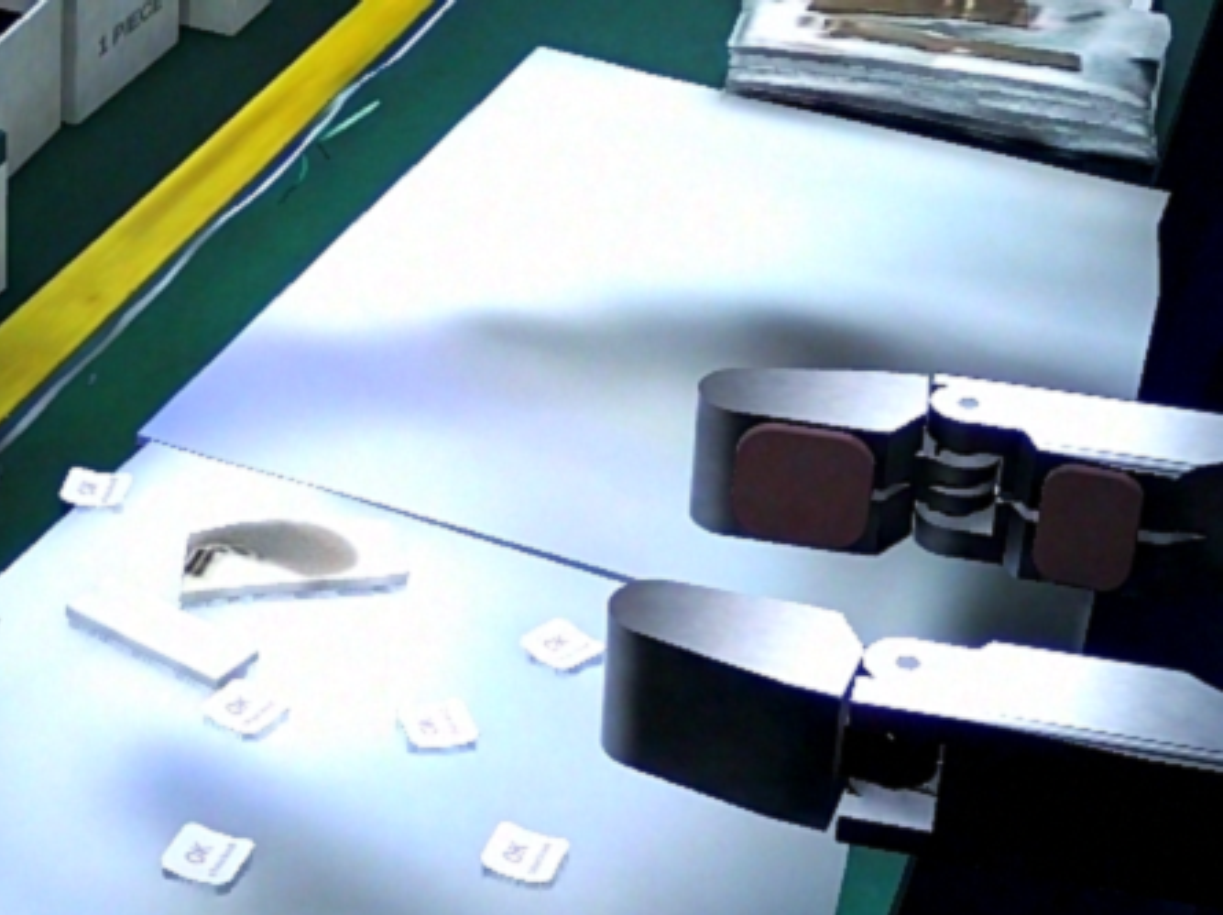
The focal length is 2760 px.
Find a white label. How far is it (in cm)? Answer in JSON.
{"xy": [545, 855], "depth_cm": 75.9}
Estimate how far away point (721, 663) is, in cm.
53.5
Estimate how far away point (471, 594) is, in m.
0.865
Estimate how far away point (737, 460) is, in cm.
62.3
